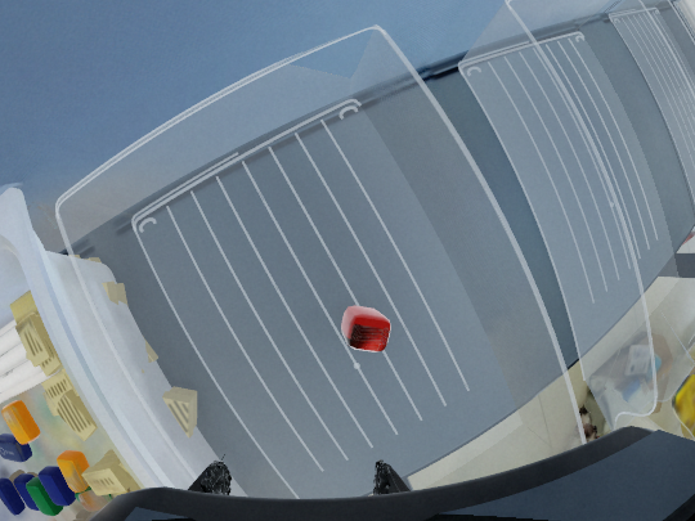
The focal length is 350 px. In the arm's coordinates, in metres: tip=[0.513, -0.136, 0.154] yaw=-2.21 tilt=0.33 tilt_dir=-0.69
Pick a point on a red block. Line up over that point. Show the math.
Red block: at (372, 332)
Spot straight below the gripper: (301, 365)
Offset right in the image ≈ 0.039 m
Offset up in the image ≈ 0.031 m
Image right, in the arm's axes = (cos(yaw), sin(yaw)) = (cos(-2.21), sin(-2.21)) = (-0.597, -0.803)
Image up, in the arm's axes = (-sin(yaw), cos(yaw)) = (0.803, -0.597)
Move = offset right × image right + offset up × image up = 0.039 × (-0.597, -0.803) + 0.031 × (0.803, -0.597) = (0.002, -0.050) m
Goal = tip + move = (0.513, -0.136) + (0.002, -0.050) = (0.515, -0.186) m
Length of the move = √(0.002² + (-0.050)²) = 0.050 m
Lined up already (within 0.02 m)? 0.050 ≥ 0.02, so no
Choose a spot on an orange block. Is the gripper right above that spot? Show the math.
Orange block: at (23, 429)
Spot straight below the gripper: (301, 365)
Offset right in the image ≈ -0.236 m
Offset up in the image ≈ -0.080 m
Image right, in the arm's axes = (cos(yaw), sin(yaw)) = (cos(-2.21), sin(-2.21)) = (-0.597, -0.803)
Image up, in the arm's axes = (-sin(yaw), cos(yaw)) = (0.803, -0.597)
Move = offset right × image right + offset up × image up = -0.236 × (-0.597, -0.803) + (-0.080) × (0.803, -0.597) = (0.077, 0.237) m
Goal = tip + move = (0.513, -0.136) + (0.077, 0.237) = (0.590, 0.101) m
Length of the move = √(0.077² + 0.237²) = 0.249 m
Lined up (within 0.02 m)? 0.249 ≥ 0.02, so no
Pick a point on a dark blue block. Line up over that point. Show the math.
Dark blue block: at (10, 452)
Spot straight below the gripper: (301, 365)
Offset right in the image ≈ -0.264 m
Offset up in the image ≈ -0.112 m
Image right, in the arm's axes = (cos(yaw), sin(yaw)) = (cos(-2.21), sin(-2.21)) = (-0.597, -0.803)
Image up, in the arm's axes = (-sin(yaw), cos(yaw)) = (0.803, -0.597)
Move = offset right × image right + offset up × image up = -0.264 × (-0.597, -0.803) + (-0.112) × (0.803, -0.597) = (0.068, 0.279) m
Goal = tip + move = (0.513, -0.136) + (0.068, 0.279) = (0.581, 0.143) m
Length of the move = √(0.068² + 0.279²) = 0.287 m
Lined up already (within 0.02 m)? 0.287 ≥ 0.02, so no
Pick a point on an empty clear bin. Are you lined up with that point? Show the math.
Empty clear bin: at (587, 160)
Spot straight below the gripper: (301, 365)
Offset right in the image ≈ 0.161 m
Offset up in the image ≈ 0.124 m
Image right, in the arm's axes = (cos(yaw), sin(yaw)) = (cos(-2.21), sin(-2.21)) = (-0.597, -0.803)
Image up, in the arm's axes = (-sin(yaw), cos(yaw)) = (0.803, -0.597)
Move = offset right × image right + offset up × image up = 0.161 × (-0.597, -0.803) + 0.124 × (0.803, -0.597) = (0.003, -0.203) m
Goal = tip + move = (0.513, -0.136) + (0.003, -0.203) = (0.516, -0.339) m
Length of the move = √(0.003² + (-0.203)²) = 0.203 m
Lined up (within 0.02 m)? 0.203 ≥ 0.02, so no
